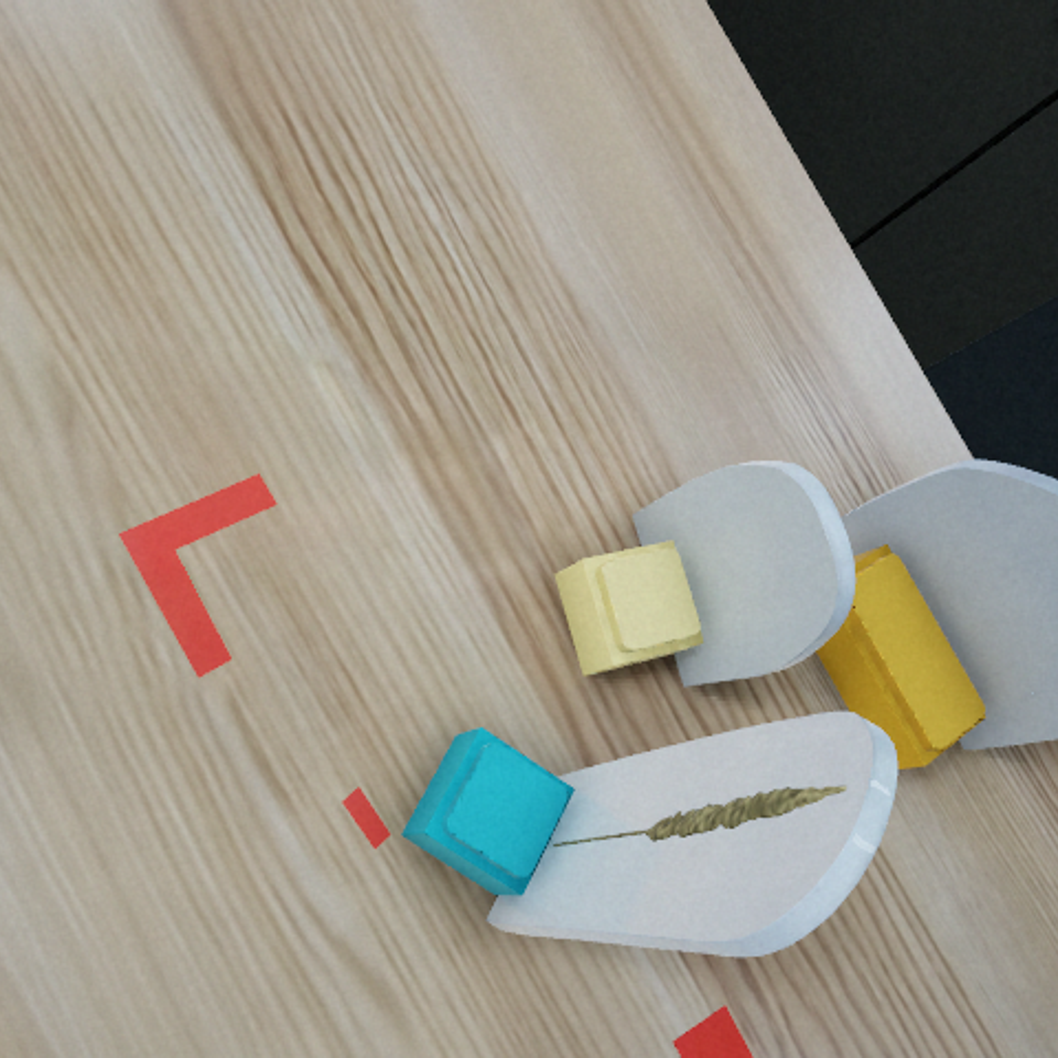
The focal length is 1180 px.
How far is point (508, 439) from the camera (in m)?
0.361
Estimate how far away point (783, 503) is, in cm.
30.0
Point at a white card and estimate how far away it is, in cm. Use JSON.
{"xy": [737, 532], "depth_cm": 32.0}
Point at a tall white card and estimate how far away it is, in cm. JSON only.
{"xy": [713, 812], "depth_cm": 23.7}
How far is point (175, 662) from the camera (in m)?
0.306
